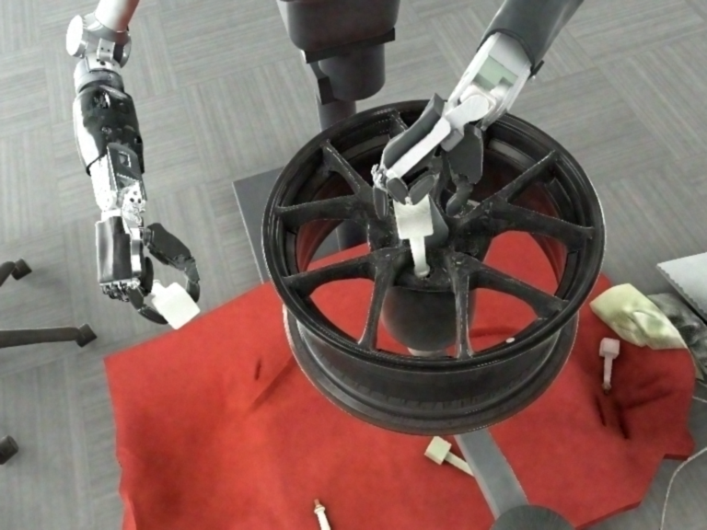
lens-to-surface at (x=121, y=303) distance - 200 centimeters.
the white block-headed rod at (x=608, y=353) distance from lens - 174 centimeters.
further back: the yellow green cloth at (x=622, y=301) or the surface at (x=506, y=34) - The yellow green cloth at (x=622, y=301).
nearest pick (the surface at (x=247, y=271), the surface at (x=104, y=20)) - The surface at (x=104, y=20).
measured depth of the surface at (x=351, y=213) - 89 centimeters.
distance camera to the surface at (x=367, y=496) - 141 centimeters.
